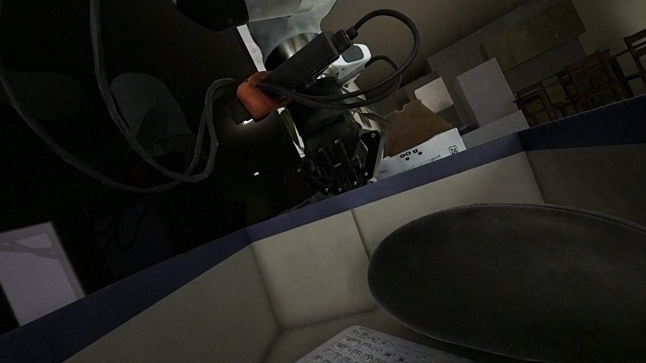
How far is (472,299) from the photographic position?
120mm

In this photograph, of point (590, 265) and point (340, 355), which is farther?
point (340, 355)

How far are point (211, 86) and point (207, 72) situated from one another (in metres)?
0.201

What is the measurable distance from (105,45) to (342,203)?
28.2cm

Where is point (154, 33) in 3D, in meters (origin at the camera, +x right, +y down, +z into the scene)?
(-0.212, -0.187, 0.334)

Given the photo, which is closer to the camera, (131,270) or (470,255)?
(470,255)

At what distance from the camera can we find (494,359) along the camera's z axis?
151 millimetres

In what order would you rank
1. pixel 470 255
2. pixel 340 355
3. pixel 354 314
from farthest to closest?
pixel 354 314, pixel 340 355, pixel 470 255

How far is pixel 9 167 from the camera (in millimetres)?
164

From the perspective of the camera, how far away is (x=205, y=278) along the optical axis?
206mm

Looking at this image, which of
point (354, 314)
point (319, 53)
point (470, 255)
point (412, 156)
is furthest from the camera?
point (412, 156)

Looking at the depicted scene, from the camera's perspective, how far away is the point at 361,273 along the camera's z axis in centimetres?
24.9

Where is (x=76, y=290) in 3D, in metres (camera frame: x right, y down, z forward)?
(-0.154, 0.068, 0.166)

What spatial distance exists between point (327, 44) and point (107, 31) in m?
0.234

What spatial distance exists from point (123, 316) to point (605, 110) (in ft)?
0.879

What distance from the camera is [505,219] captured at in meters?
0.117

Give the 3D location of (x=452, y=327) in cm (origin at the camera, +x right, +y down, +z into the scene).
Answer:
(6.4, 7.2, 13.1)

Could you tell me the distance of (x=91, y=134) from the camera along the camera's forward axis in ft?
0.703

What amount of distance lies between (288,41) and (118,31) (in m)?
0.182

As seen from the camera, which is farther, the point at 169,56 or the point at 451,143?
the point at 451,143

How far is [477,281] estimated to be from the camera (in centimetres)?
11.7

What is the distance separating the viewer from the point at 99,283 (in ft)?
0.580

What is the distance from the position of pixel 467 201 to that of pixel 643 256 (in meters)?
0.138
